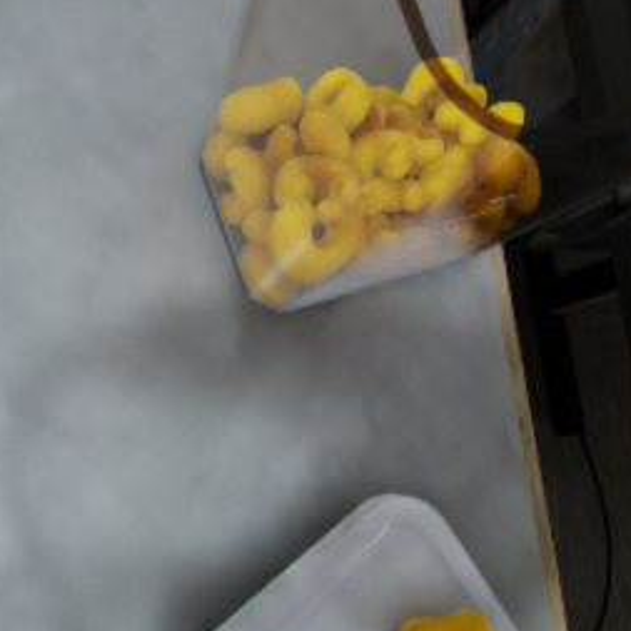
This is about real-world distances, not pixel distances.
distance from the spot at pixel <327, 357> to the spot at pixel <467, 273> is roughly 9.6 cm
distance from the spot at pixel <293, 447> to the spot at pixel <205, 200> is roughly 11.9 cm
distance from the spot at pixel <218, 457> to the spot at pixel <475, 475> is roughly 13.1 cm
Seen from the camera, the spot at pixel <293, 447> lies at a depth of 23.9 cm.
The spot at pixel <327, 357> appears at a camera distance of 25.7 cm.
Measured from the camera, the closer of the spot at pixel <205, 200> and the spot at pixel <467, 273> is the spot at pixel <205, 200>.
